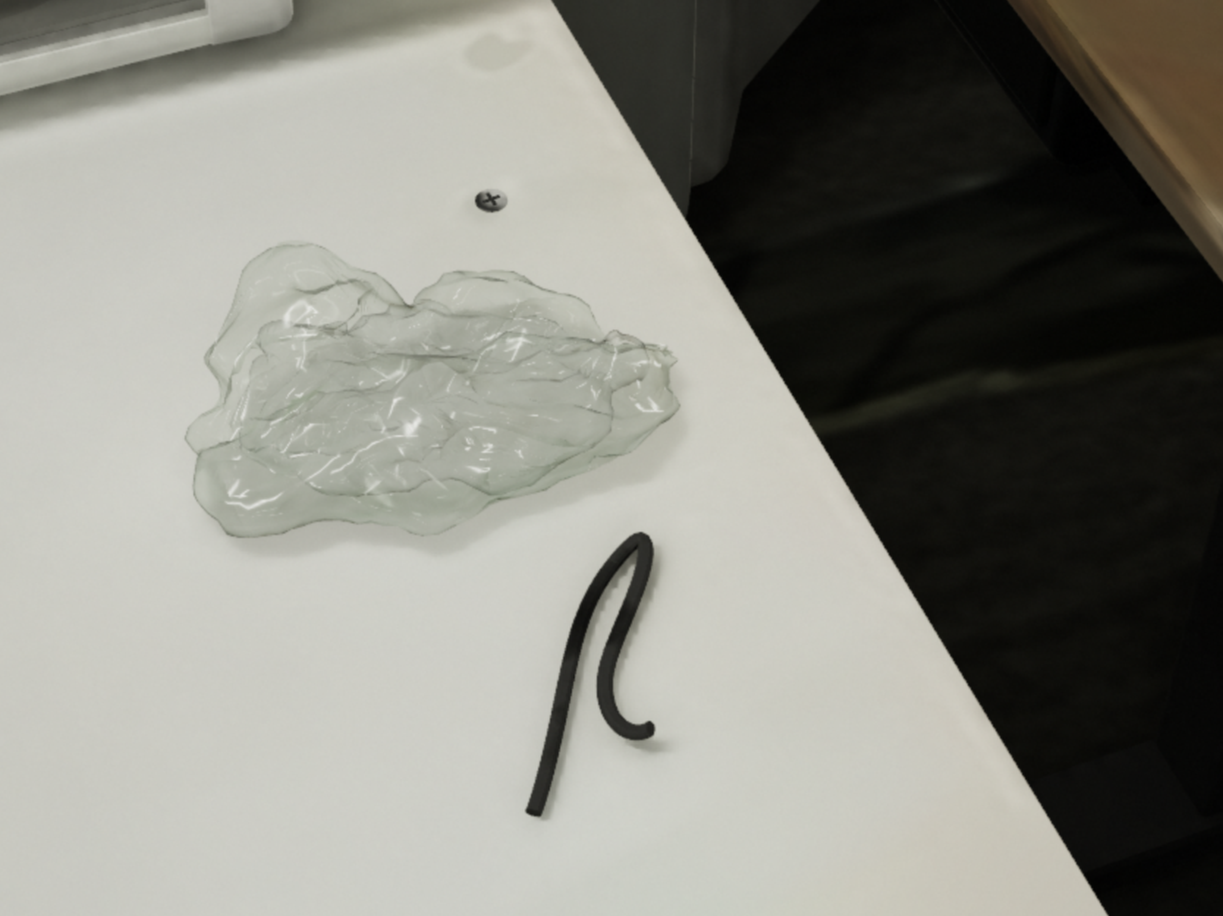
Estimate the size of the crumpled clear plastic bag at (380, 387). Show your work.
True span ≈ 9.1 cm
Edges: (218, 389), (671, 385)
Apparent span = √((671 − 218)² + (389 − 385)²) = 453 px
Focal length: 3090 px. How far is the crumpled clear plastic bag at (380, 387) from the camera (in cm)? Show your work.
Distance = focal length × true span / apparent span = 3090 × 9.1 / 453 = 62.1 cm
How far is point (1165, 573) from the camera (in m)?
1.638
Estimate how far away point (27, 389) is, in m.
0.638
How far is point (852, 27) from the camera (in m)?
1.929
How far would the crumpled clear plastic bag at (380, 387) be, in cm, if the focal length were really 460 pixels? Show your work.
Distance = focal length × true span / apparent span = 460 × 9.1 / 453 = 9.2 cm
